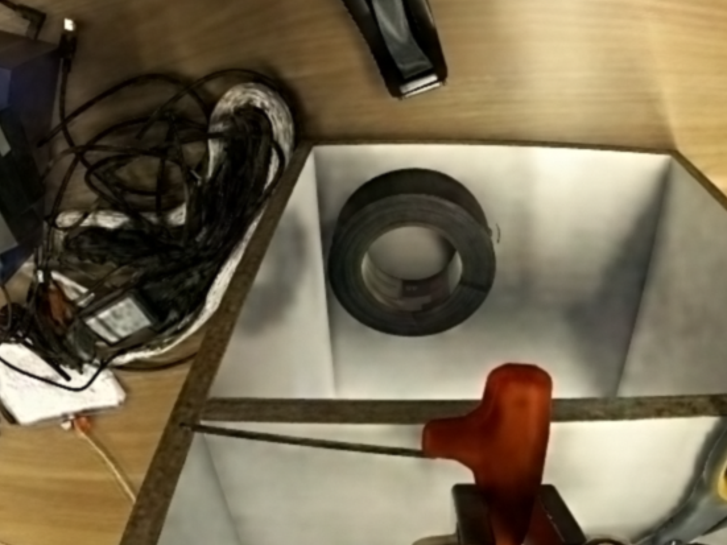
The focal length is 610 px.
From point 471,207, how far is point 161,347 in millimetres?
333

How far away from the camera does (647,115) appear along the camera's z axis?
1.467 ft

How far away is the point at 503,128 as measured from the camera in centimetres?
46.6

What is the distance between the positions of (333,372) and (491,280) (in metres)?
0.198

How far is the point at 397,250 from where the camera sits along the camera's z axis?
51.0cm

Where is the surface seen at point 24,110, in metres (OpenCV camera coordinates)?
(-0.268, -0.133, 0.423)

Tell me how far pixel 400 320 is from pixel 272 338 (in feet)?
0.566

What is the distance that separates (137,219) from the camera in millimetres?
495

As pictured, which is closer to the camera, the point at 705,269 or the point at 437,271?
the point at 705,269

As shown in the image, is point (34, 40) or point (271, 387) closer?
point (271, 387)

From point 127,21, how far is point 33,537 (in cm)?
81.4

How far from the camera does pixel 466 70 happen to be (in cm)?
44.5

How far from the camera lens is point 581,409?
0.206m

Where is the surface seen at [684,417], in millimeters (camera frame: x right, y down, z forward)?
(118, 52, 198)

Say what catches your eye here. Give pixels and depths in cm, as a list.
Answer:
- orange hex key (500, 449): 14.2 cm
- black tape roll (355, 224): 44.3 cm

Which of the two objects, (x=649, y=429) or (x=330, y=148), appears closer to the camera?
(x=649, y=429)

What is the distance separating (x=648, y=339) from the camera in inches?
19.50

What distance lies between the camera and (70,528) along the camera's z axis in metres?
0.799
